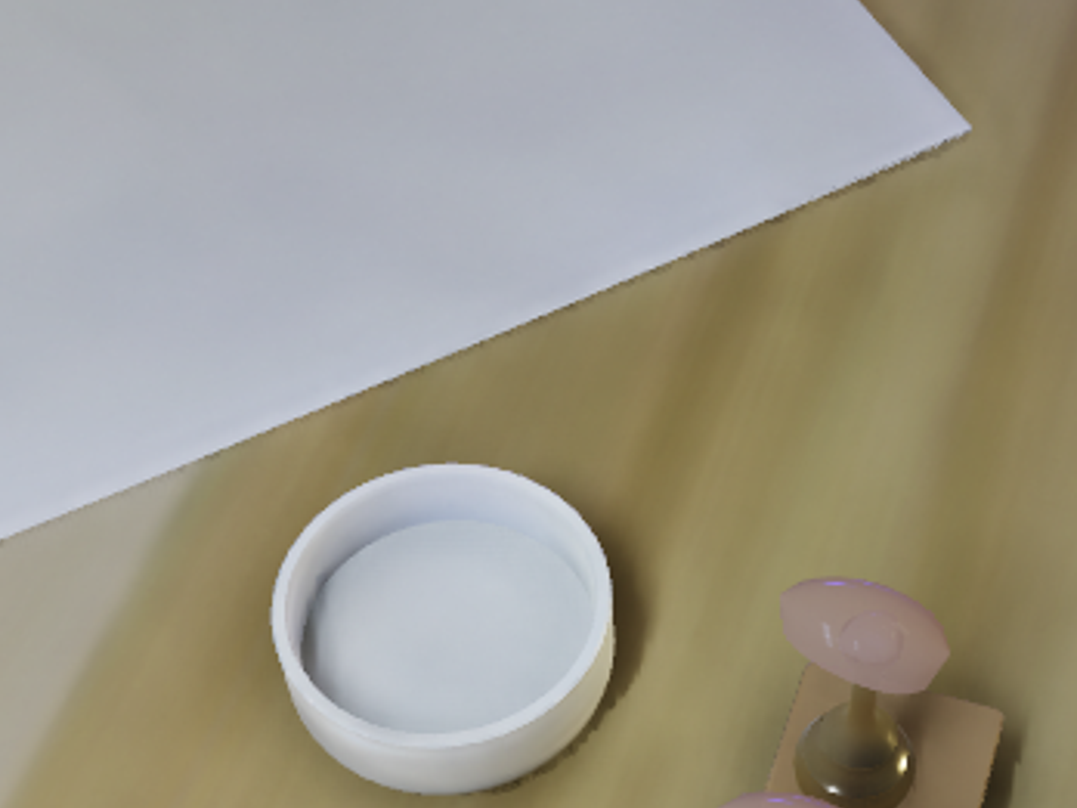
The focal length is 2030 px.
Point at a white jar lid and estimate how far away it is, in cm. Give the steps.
Position in the image: (379, 651)
Opposite edges: (273, 629), (612, 629)
Apparent size = 612 - 273 = 339 px
Real size: about 3.3 cm
Depth = focal length * real size / apparent size = 2030 * 3.3 / 339 = 19.8 cm
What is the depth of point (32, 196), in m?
0.238
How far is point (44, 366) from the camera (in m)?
0.228
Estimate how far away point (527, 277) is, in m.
0.234
